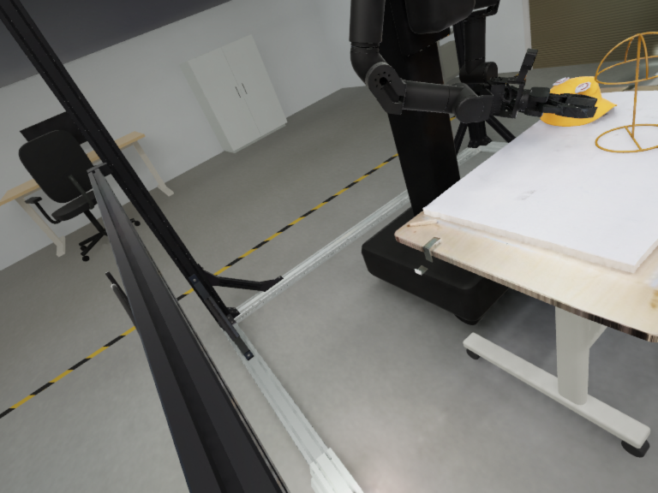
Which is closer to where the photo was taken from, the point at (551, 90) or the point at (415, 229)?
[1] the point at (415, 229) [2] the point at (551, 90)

1

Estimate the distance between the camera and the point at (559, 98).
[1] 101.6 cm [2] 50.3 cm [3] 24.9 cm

1

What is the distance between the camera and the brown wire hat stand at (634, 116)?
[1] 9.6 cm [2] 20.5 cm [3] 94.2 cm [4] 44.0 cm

3

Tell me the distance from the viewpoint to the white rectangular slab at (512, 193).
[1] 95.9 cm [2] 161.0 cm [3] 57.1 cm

1

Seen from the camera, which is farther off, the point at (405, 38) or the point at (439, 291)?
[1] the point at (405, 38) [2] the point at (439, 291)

2

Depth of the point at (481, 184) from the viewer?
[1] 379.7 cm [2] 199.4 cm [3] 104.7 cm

3

